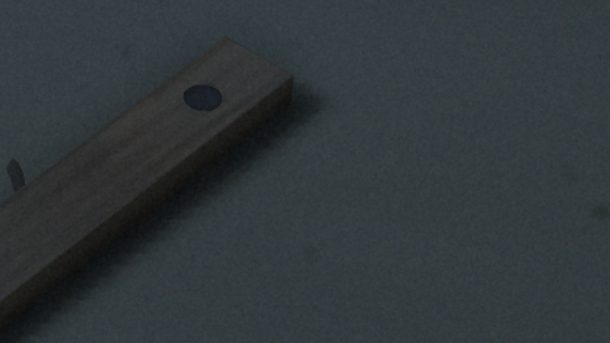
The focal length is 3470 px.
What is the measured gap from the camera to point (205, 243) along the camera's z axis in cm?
64.5

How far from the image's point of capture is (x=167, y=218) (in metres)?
0.650

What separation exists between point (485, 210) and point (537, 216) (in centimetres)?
1.0

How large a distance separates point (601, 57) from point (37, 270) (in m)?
0.134

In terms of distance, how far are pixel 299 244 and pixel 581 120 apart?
6.8 centimetres

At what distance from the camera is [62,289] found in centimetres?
63.3

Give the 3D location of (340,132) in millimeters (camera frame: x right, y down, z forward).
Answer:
(7, -8, 671)

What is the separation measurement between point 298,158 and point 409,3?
0.053 m

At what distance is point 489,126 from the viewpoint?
67.6cm

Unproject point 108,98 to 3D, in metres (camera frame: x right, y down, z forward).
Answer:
(-0.038, -0.014, 0.673)

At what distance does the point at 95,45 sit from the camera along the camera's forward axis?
68.4 centimetres

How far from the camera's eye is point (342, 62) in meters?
0.686

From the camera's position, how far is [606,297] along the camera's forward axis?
64.3cm

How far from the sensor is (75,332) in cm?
62.6

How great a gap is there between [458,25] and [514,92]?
2.2cm

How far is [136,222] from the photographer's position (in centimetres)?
64.7

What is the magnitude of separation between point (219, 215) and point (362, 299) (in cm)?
3.4

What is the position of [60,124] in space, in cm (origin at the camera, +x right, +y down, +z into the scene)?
(-4.7, -0.9, 66.6)
